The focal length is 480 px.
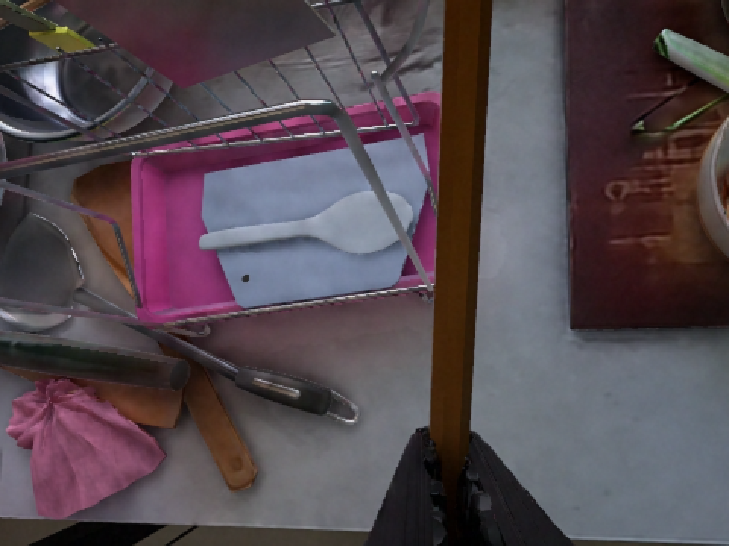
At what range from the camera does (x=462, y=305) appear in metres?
0.06

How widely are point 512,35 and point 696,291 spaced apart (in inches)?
10.10

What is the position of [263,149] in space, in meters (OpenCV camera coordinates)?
(-0.084, -0.104, 0.415)

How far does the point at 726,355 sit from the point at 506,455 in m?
0.18

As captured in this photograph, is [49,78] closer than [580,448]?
No

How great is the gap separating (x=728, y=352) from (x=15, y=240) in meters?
0.61

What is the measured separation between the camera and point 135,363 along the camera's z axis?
39.9 centimetres

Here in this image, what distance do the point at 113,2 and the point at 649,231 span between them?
0.35m

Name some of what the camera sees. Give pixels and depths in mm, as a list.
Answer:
- cutting board [271,261]: 382 mm
- pink cloth [102,458]: 423 mm
- white rice paddle [356,232]: 368 mm

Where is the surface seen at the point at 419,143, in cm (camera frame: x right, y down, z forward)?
(4.5, -10.4, 38.3)

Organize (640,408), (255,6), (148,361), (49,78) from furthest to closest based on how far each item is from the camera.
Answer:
(49,78), (148,361), (640,408), (255,6)

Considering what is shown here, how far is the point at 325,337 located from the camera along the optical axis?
0.41 meters

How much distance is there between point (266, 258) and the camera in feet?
1.26

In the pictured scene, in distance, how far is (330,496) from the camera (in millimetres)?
385

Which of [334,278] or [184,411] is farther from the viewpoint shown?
[184,411]

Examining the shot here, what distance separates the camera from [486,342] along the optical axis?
0.37m

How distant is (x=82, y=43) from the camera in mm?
315

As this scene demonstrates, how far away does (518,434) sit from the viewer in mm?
358
